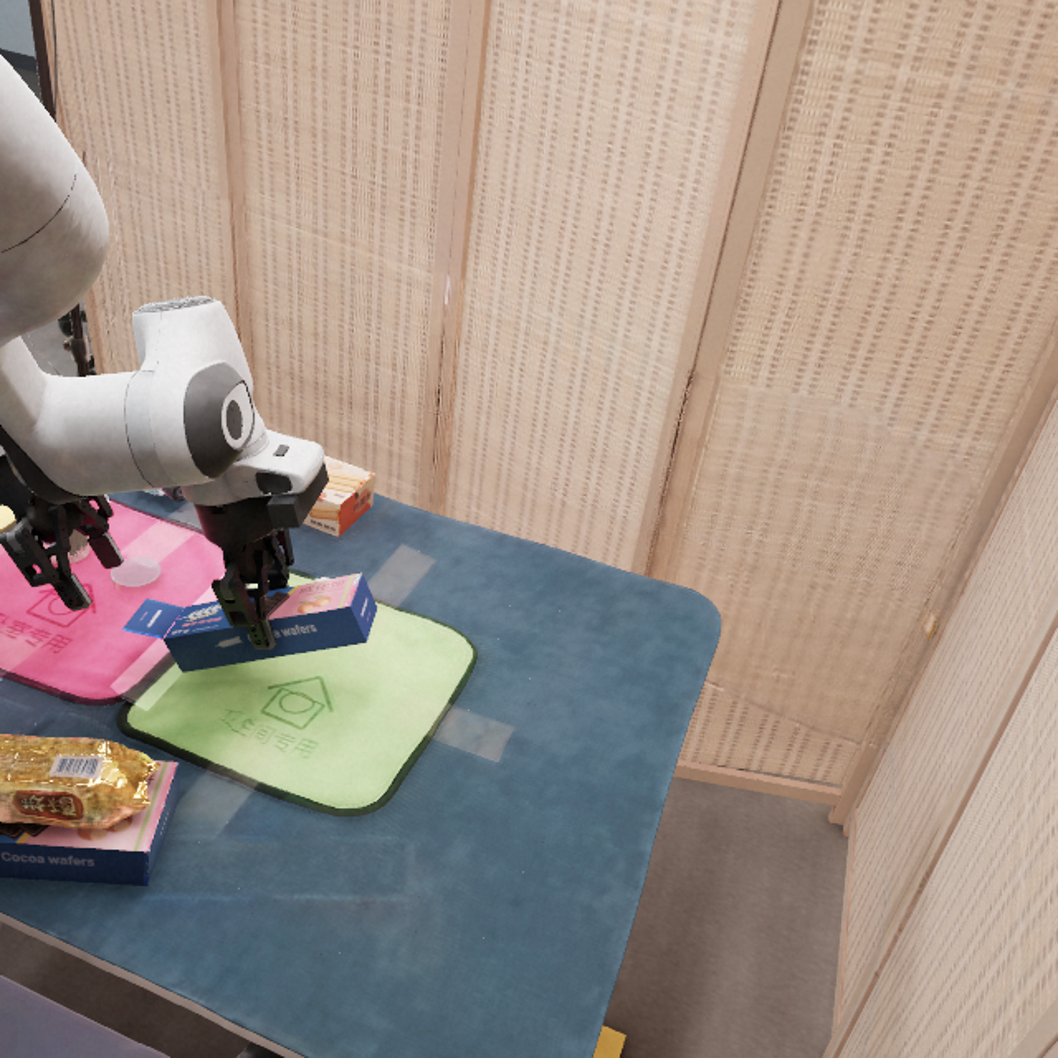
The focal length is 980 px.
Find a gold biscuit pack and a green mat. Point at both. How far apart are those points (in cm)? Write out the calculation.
Gold biscuit pack: at (101, 795), depth ≈ 80.6 cm
Green mat: at (311, 711), depth ≈ 101.6 cm
Gap in the image plane ≈ 12.9 cm
Depth gap = 101.6 - 80.6 = 21.0 cm
Total distance = √(gap in the image plane² + depth gap²) = √(12.9² + 21.0²) = 24.6 cm
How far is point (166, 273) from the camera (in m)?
2.026
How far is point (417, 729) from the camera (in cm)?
101.5
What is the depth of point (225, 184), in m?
1.810
